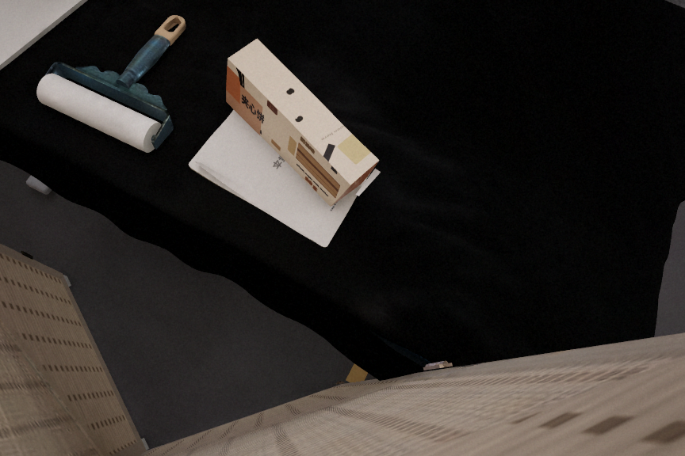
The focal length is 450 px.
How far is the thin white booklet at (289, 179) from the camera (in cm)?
60.3
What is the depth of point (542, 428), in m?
0.161
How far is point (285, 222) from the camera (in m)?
0.561
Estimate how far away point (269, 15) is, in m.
0.679
